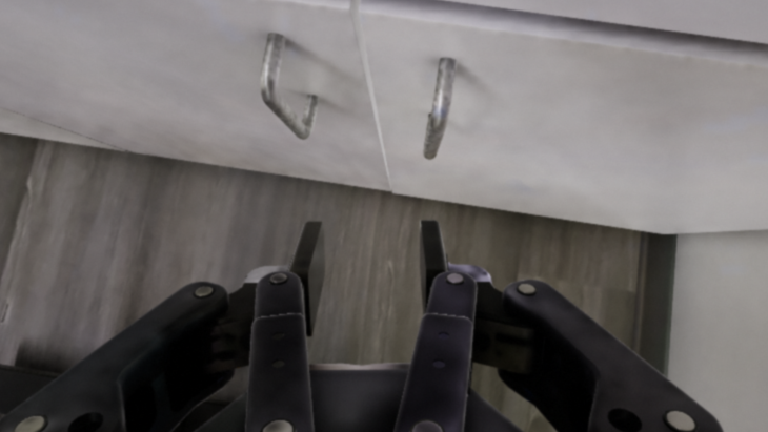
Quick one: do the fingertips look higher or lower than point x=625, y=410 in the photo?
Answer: In the photo, the fingertips appear higher than point x=625, y=410.
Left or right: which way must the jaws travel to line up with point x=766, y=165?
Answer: To center on point x=766, y=165, the arm must translate right.
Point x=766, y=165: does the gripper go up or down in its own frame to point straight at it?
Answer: To aim directly at point x=766, y=165, the end effector must shift, in its own frame, down.
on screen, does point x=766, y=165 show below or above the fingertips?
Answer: In the photo, point x=766, y=165 is above the fingertips.
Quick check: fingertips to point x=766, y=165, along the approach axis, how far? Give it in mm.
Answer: The along-axis distance from the fingertips to point x=766, y=165 works out to 145 millimeters.
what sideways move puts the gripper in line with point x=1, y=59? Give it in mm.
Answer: Relative to the jaws, the side-to-side position of point x=1, y=59 is 263 millimeters left.
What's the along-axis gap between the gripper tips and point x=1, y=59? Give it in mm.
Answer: Measured along the approach axis, the fingertips are short of point x=1, y=59 by 206 millimeters.
